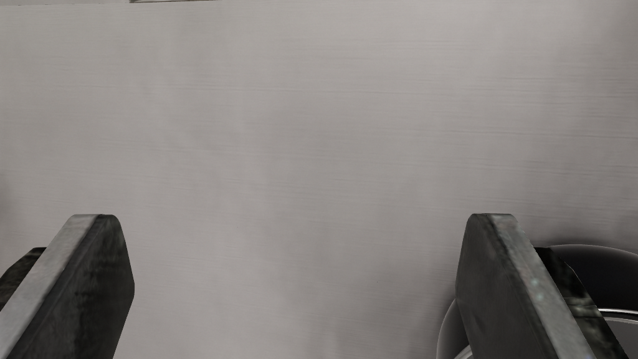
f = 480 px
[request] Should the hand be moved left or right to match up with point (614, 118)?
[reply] right
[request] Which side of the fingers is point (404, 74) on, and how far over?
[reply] 7.5 centimetres right
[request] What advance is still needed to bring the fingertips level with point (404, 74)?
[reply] about 30.1 centimetres
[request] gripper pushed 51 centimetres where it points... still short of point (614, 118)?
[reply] no
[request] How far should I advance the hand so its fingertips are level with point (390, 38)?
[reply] about 30.8 centimetres
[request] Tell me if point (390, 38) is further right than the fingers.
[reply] yes
